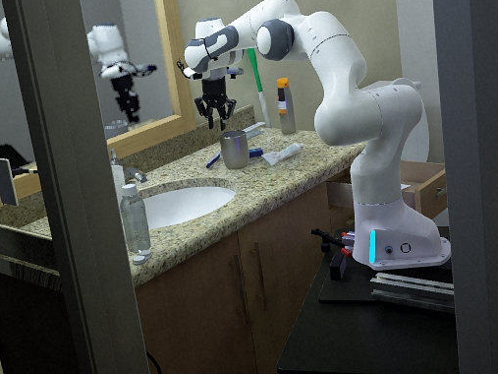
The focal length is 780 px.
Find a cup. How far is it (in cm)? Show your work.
Pixel: (239, 160)
Endpoints: (222, 151), (248, 148)
Span in the image = √((248 - 222)² + (151 - 148)²) = 26 px
Actual span ≈ 8.2 cm
Depth = focal length · actual span / span in the image = 780 · 8.2 / 26 = 246.0 cm
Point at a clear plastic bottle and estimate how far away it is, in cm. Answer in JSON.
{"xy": [142, 236], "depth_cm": 186.2}
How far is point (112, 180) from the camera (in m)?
1.591
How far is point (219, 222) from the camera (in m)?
1.992
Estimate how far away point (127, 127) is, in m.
2.460
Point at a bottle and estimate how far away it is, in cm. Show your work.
Pixel: (285, 113)
Endpoints: (282, 77), (289, 134)
Span in the image = √((289 - 282)² + (134 - 77)²) = 57 px
Actual span ≈ 20.0 cm
Depth = focal length · actual span / span in the image = 780 · 20.0 / 57 = 273.7 cm
